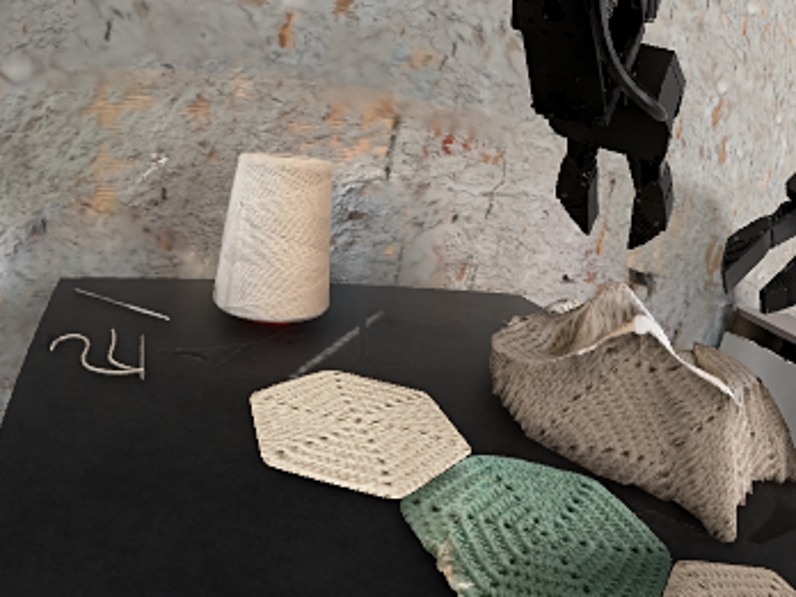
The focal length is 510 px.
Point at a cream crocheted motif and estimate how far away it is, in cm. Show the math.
Location: (383, 444)
Opposite edges: (252, 406), (461, 459)
Apparent size = √((461 − 252)² + (459 − 406)²) = 216 px
Physical size ≈ 15.7 cm
Depth = focal length × physical size / apparent size = 510 × 15.7 / 216 = 37.1 cm
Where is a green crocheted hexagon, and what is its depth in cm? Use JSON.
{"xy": [522, 554], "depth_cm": 27.4}
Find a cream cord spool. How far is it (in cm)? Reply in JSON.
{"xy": [266, 245], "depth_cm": 45.6}
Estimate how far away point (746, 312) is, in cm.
115.9
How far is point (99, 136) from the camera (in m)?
0.484
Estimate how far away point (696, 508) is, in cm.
34.0
